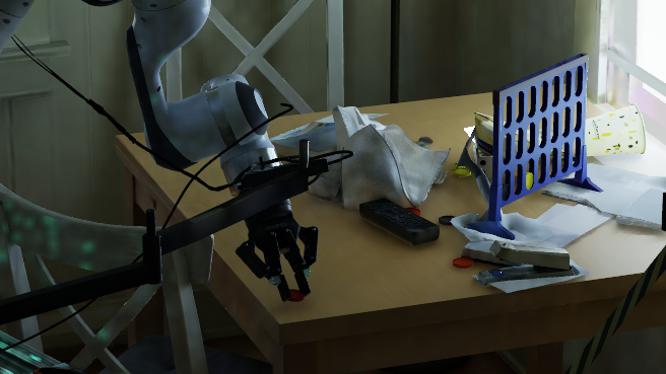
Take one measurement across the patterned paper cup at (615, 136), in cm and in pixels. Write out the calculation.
Actual size ≈ 7.6 cm
Opposite edges: (614, 110), (616, 153)
Apparent size = √((616 − 614)² + (153 − 110)²) = 43 px
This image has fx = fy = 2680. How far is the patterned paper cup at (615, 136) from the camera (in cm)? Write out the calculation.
Distance from the camera = focal length × actual size / apparent size = 2680 × 7.6 / 43 = 473.7 cm
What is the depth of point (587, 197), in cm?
450.7
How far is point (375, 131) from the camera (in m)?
4.458
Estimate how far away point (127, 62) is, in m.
5.491
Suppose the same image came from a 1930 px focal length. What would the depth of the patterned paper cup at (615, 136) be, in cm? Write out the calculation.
Distance from the camera = focal length × actual size / apparent size = 1930 × 7.6 / 43 = 341.1 cm
